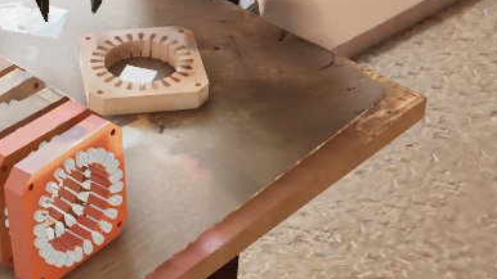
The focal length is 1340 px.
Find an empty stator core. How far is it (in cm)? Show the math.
Pixel: (177, 52)
Edge pixels: (82, 74), (203, 65)
Apparent size = sqrt((203 - 82)^2 + (74 - 65)^2) = 121 px
Real size ≈ 13.1 cm
Depth = focal length * real size / apparent size = 1340 * 13.1 / 121 = 145.1 cm
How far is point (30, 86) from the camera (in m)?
1.26
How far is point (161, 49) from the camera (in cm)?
148.8
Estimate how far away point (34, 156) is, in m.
1.16
